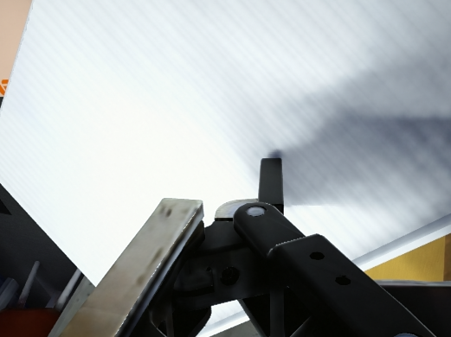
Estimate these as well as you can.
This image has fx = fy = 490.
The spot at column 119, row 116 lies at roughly 20.1 cm from the camera.
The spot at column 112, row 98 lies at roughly 19.8 cm from the camera.
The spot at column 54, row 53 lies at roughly 20.3 cm from the camera.
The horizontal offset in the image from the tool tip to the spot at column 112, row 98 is 9.9 cm to the left.
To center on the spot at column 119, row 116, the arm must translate left.
